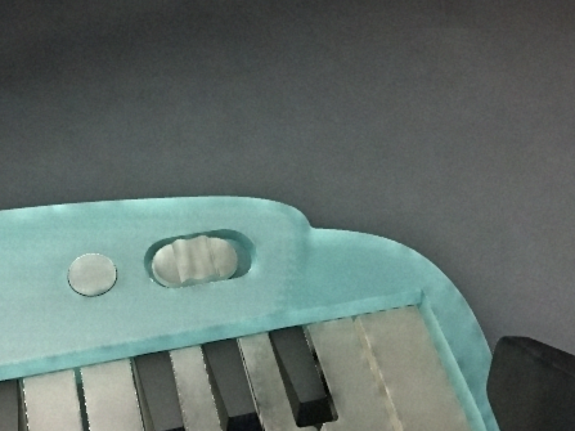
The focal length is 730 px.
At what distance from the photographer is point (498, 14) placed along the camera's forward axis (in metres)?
0.268

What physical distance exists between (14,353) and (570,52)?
20.7 cm

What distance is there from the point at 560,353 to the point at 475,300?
0.087 m

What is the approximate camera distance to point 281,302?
0.505ft

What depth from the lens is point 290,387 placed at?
14.4 centimetres

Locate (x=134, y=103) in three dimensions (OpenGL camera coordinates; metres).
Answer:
(-0.047, 0.034, -0.220)

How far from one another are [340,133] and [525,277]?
0.216ft

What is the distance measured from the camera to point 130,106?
0.720 ft

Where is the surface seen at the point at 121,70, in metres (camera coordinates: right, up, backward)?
(-0.053, 0.046, -0.229)

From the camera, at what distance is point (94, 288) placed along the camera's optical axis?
5.81 inches

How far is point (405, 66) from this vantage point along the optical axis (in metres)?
0.246

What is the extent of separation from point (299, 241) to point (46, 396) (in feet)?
0.210

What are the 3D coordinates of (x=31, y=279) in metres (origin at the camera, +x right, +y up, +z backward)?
(-0.054, -0.014, -0.148)

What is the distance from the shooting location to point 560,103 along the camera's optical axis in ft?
0.800

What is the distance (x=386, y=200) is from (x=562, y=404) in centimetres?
11.6

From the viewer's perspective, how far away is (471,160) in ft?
0.735

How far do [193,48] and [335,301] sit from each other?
0.117 meters

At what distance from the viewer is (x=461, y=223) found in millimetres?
209
